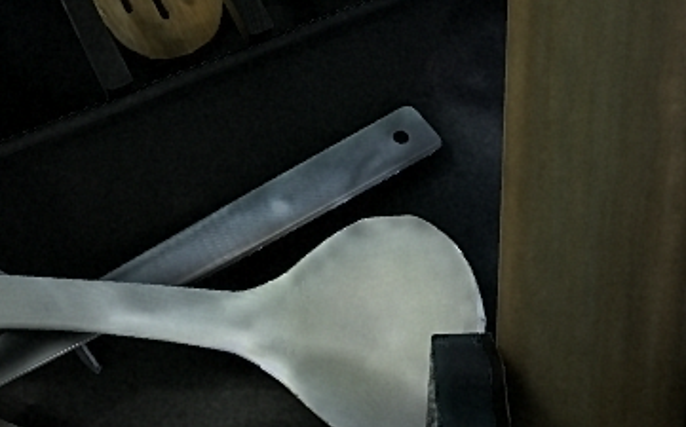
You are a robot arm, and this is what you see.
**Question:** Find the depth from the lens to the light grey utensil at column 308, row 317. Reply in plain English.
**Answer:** That's 46.1 cm.

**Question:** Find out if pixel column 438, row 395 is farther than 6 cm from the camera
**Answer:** yes

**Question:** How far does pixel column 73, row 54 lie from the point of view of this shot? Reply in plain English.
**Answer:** Depth: 57.1 cm.

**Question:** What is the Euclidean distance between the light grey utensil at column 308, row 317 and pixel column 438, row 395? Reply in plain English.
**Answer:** Roughly 31.3 cm in a straight line.

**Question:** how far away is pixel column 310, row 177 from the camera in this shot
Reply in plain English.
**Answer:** Depth: 47.6 cm.

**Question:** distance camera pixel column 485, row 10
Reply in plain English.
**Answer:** Close to 52.6 cm.

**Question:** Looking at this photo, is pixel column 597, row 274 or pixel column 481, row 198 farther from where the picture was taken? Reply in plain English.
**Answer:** It's pixel column 481, row 198.

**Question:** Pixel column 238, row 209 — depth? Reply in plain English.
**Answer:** I'd say 46.5 cm.

